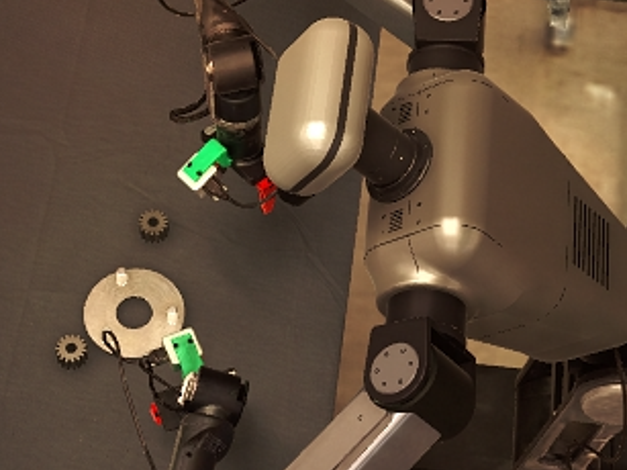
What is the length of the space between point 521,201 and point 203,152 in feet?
1.486

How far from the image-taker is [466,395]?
194.6 cm

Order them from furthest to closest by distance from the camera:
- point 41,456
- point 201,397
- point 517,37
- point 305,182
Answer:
point 517,37
point 41,456
point 201,397
point 305,182

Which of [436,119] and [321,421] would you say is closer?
[436,119]

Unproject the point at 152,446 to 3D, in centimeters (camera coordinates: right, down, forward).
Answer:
(-21.4, 28.0, 239.4)

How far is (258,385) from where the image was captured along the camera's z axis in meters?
2.444

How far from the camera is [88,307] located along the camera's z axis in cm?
248.6

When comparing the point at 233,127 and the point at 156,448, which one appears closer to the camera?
the point at 233,127

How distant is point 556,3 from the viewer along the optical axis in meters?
3.815

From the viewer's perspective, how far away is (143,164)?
2615mm

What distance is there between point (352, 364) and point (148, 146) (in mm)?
965

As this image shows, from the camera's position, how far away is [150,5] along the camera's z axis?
2760 mm

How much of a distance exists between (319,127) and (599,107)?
201.7 cm

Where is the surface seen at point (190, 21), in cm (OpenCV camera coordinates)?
(-18.6, -32.4, 274.7)

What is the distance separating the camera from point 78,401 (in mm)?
2424

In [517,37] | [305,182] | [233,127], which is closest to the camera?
[305,182]

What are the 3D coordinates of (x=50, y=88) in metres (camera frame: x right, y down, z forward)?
(-0.388, -0.215, 2.676)

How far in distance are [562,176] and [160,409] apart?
581mm

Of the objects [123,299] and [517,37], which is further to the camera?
[517,37]

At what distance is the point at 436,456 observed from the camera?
3029mm

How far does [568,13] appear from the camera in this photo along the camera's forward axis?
12.813 ft

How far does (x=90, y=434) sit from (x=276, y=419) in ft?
0.811

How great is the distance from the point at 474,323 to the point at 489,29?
1912mm
